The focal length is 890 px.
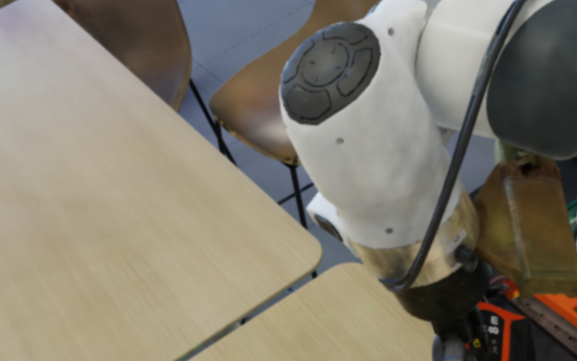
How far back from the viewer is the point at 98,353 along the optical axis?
4.733ft

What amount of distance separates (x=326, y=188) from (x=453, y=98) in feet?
0.32

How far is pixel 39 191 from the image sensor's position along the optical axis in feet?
5.93

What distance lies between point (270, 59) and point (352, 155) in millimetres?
1887

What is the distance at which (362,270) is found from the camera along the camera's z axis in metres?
1.44

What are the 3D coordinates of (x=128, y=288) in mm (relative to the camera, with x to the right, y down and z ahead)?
(-278, 187, 1537)

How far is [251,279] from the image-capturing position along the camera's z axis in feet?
4.87

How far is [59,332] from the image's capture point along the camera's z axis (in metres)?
1.50

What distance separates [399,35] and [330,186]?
0.336 feet

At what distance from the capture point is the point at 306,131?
1.749ft

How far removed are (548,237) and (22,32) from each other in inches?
79.76

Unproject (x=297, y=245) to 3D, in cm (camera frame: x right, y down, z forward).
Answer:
(1.4, 10.9, 151.7)

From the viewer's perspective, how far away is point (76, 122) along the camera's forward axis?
1.97 meters

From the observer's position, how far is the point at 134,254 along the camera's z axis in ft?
5.24

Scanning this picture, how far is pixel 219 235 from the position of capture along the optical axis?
5.189ft

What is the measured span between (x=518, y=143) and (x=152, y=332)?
1001mm

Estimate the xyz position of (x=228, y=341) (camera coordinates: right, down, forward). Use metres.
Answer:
(-0.095, 0.250, 1.398)

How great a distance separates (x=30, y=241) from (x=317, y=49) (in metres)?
1.27
